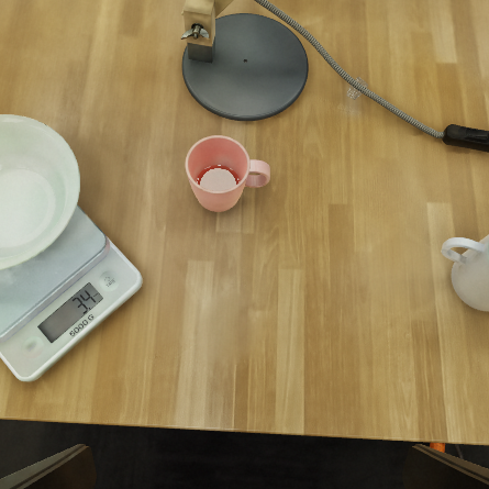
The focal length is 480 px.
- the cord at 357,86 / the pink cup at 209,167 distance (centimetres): 19.2
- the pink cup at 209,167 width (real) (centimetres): 6.4
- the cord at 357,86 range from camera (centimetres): 54.2
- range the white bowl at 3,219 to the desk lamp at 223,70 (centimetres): 29.3
